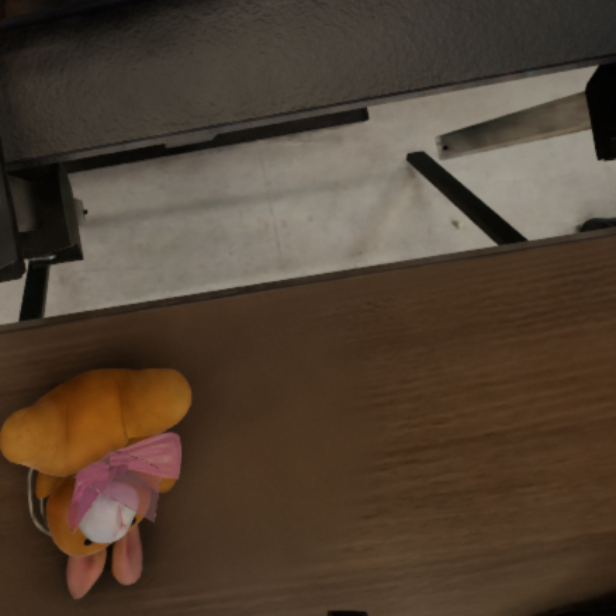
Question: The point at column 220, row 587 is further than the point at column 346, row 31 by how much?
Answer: 6.1 centimeters

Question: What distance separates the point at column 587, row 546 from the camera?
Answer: 25.3 centimeters

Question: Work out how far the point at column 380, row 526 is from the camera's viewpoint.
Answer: 22.7 centimeters

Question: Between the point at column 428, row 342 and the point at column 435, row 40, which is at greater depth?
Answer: the point at column 428, row 342

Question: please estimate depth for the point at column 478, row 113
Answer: 99.4 centimeters

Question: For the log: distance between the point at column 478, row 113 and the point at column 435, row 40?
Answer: 91.6 centimeters

